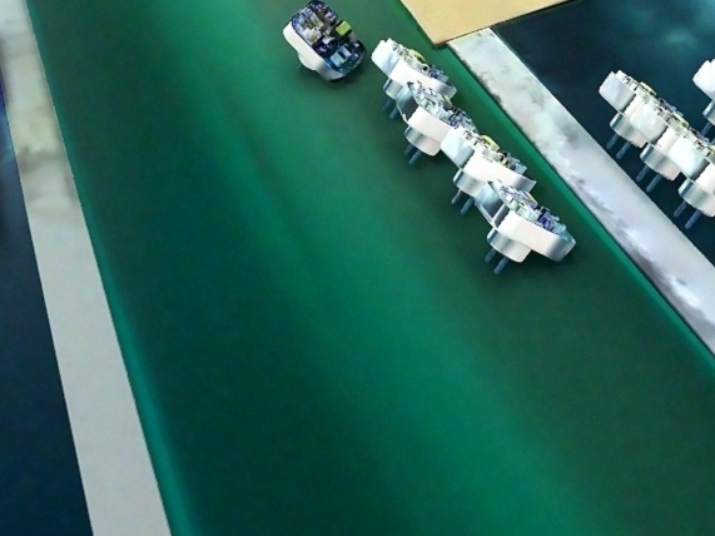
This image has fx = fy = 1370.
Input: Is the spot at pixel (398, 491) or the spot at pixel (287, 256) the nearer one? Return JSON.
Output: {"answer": "spot at pixel (398, 491)"}
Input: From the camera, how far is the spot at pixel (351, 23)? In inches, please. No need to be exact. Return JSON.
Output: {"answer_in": 60}
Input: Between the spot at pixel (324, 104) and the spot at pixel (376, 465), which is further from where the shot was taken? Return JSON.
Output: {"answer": "spot at pixel (324, 104)"}
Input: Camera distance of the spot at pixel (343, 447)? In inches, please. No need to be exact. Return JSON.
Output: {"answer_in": 40}
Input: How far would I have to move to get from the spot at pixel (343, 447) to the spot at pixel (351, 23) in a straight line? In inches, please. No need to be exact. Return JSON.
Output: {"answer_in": 26}
